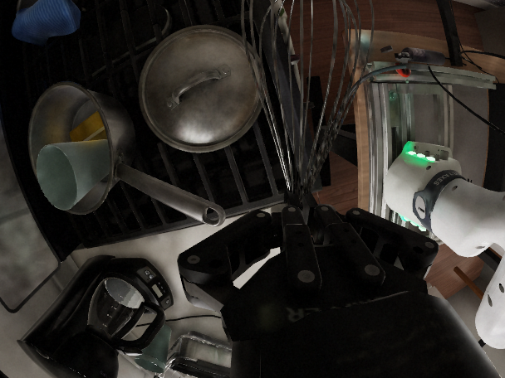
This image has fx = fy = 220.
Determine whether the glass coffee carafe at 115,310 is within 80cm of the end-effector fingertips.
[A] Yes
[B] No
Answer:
[A] Yes
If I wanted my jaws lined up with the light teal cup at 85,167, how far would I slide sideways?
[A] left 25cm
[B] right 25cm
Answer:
[A] left 25cm
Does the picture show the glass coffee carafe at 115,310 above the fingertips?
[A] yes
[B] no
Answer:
[B] no
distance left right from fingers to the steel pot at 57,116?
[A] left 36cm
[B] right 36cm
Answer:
[A] left 36cm
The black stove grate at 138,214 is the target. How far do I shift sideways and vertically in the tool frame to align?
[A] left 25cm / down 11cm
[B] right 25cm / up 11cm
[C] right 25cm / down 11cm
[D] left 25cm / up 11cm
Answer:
[A] left 25cm / down 11cm
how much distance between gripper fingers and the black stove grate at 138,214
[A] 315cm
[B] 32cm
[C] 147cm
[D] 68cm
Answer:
[B] 32cm
